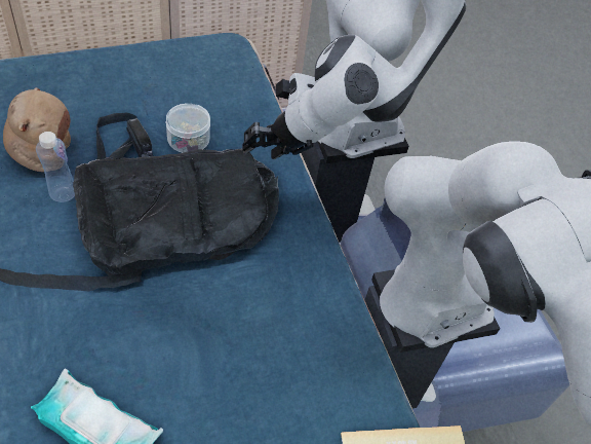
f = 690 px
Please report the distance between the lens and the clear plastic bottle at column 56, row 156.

1.37 m

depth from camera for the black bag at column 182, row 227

1.39 m

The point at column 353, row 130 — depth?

1.59 m

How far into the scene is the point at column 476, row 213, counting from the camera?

0.91 m

